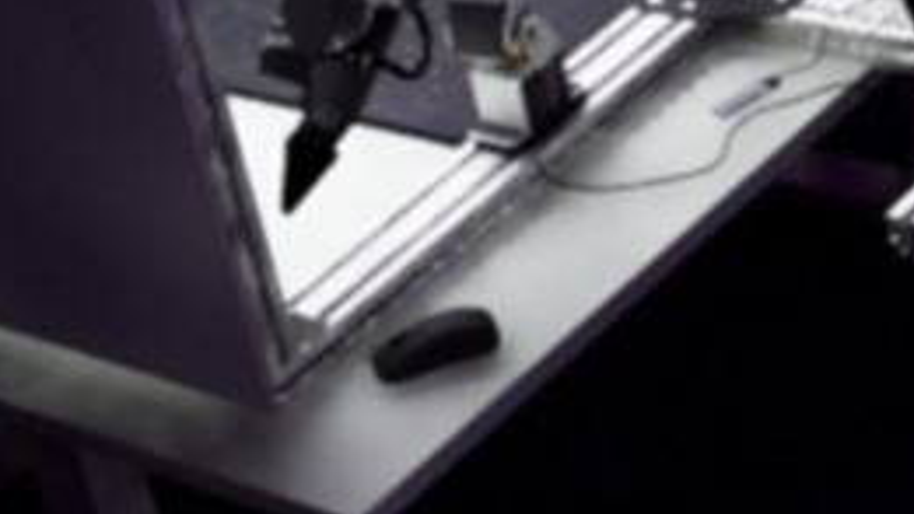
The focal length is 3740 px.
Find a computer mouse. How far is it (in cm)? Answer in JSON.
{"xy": [446, 344], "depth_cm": 323.8}
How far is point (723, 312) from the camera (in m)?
4.564
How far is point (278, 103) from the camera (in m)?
3.731
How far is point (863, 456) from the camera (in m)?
4.242
